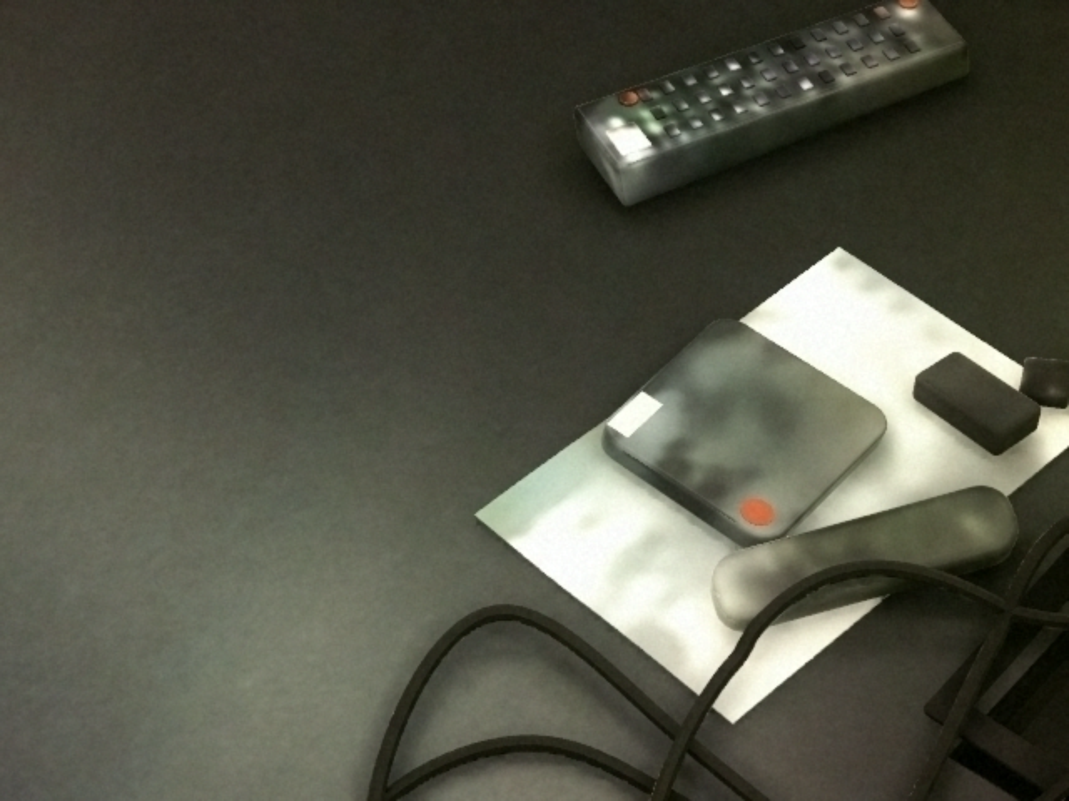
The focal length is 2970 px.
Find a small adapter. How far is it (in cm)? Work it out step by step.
Pixel: (1001, 419)
Edges: (924, 368), (1027, 437)
Size in pixels = sqrt((1027 - 924)**2 + (437 - 368)**2) = 124 px
Actual size ~ 4.6 cm
Depth = focal length * actual size / size in pixels = 2970 * 4.6 / 124 = 110.2 cm
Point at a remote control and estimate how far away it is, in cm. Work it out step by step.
Pixel: (899, 50)
Edges: (591, 160), (956, 33)
Size in pixels = sqrt((956 - 591)**2 + (160 - 33)**2) = 386 px
Actual size ~ 16.7 cm
Depth = focal length * actual size / size in pixels = 2970 * 16.7 / 386 = 128.5 cm
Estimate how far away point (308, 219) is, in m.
1.203
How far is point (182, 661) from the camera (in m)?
1.053
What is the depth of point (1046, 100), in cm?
123.3
